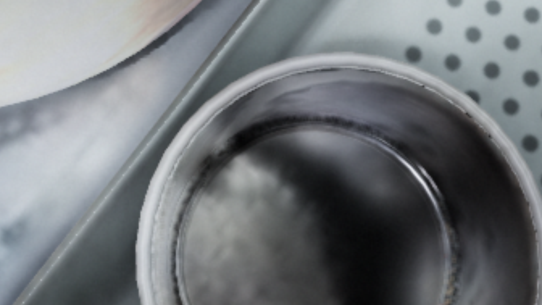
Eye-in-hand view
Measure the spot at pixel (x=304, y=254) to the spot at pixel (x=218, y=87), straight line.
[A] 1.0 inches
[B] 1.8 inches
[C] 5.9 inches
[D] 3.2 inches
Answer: [A]
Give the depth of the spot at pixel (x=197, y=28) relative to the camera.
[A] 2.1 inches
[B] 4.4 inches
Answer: [B]
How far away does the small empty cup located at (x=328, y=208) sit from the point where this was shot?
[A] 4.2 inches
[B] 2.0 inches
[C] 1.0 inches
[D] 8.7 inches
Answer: [A]
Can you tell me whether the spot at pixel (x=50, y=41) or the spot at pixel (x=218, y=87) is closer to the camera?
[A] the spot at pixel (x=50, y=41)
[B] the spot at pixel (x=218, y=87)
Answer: [A]
